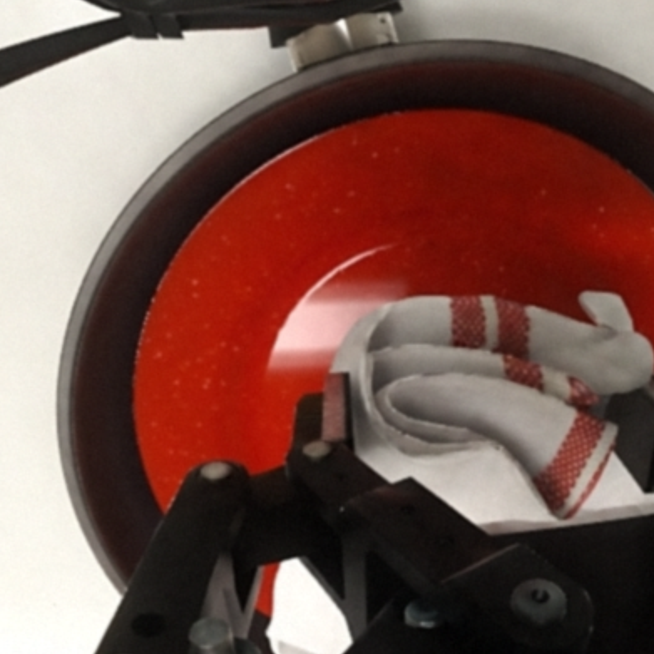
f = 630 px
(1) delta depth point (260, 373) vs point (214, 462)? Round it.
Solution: About 15 cm.
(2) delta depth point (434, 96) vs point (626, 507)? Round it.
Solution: About 12 cm.
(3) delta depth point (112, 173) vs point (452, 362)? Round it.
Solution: About 9 cm.
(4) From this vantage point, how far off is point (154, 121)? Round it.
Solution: It's about 24 cm away.
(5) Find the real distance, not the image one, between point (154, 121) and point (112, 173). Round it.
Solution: About 3 cm.
